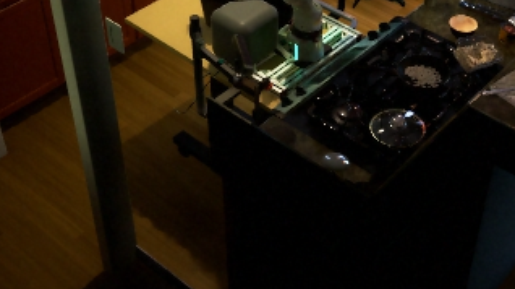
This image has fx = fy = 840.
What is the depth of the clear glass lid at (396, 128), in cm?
288.0
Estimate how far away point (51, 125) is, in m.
4.190
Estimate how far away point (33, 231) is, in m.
3.672
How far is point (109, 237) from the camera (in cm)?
337.5
